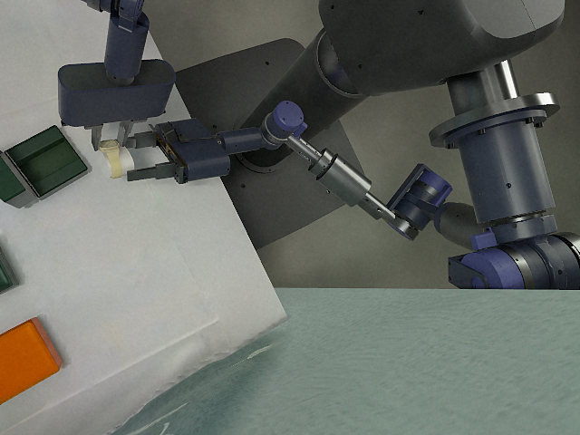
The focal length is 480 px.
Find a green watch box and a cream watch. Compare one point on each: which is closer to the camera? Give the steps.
Green watch box: at (30, 162), depth ≈ 90.8 cm
Cream watch: at (113, 152), depth ≈ 80.3 cm
Comparison: 80.3 < 90.8
Closer to the camera: cream watch
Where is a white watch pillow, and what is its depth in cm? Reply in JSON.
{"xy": [128, 164], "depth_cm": 81.2}
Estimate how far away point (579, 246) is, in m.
0.645
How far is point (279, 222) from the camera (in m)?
1.445
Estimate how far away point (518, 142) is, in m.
0.634
